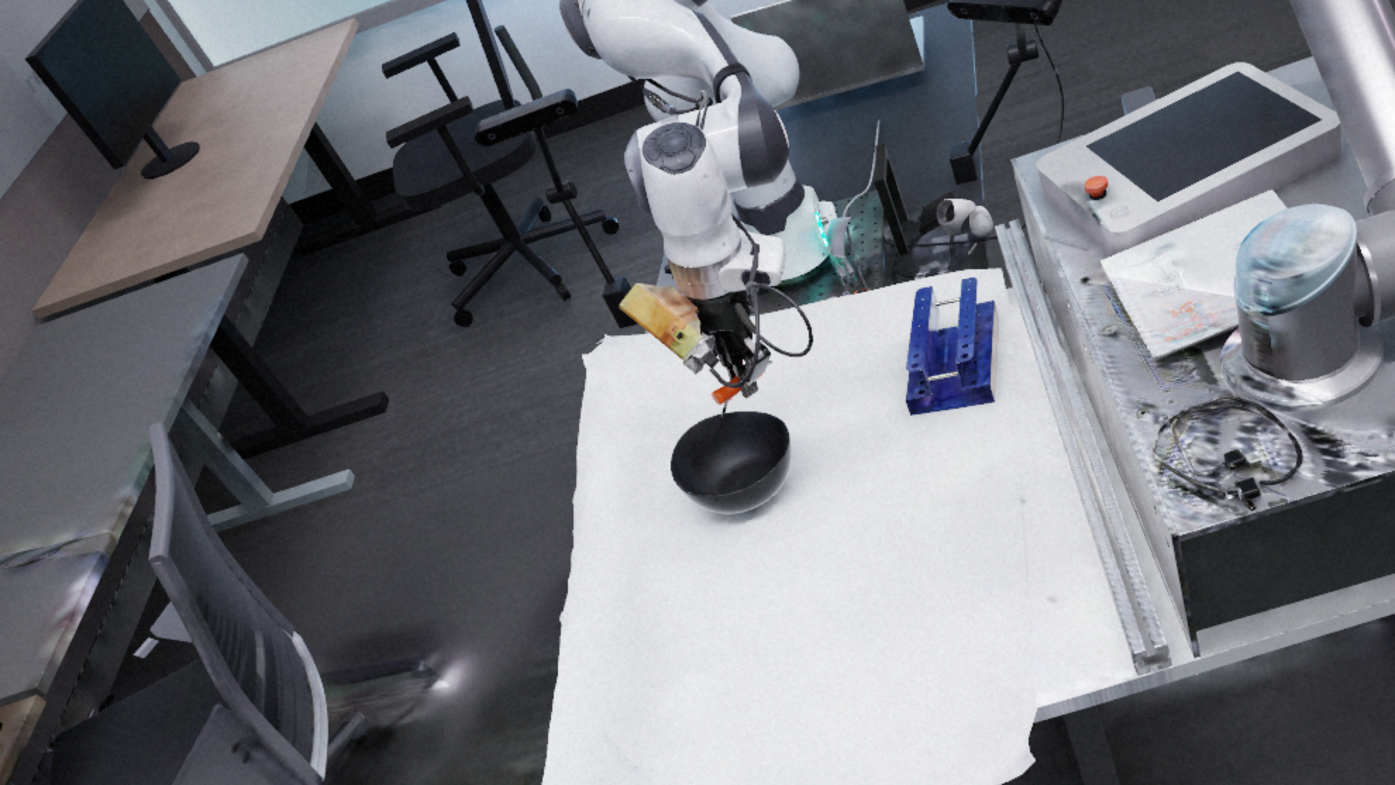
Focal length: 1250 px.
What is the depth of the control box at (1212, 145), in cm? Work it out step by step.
Real size ~ 33.3 cm
Opposite edges: (1065, 216), (1310, 98)
Apparent size = sqrt((1310 - 1065)**2 + (216 - 98)**2) = 272 px
Distance = focal length * real size / apparent size = 1250 * 33.3 / 272 = 153.0 cm
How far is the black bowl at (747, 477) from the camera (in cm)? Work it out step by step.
Real size ~ 17.2 cm
Opposite edges: (671, 462), (790, 462)
Apparent size = 790 - 671 = 119 px
Distance = focal length * real size / apparent size = 1250 * 17.2 / 119 = 180.7 cm
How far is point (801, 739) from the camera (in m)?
1.42
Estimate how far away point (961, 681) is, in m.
1.41
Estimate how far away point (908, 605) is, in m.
1.51
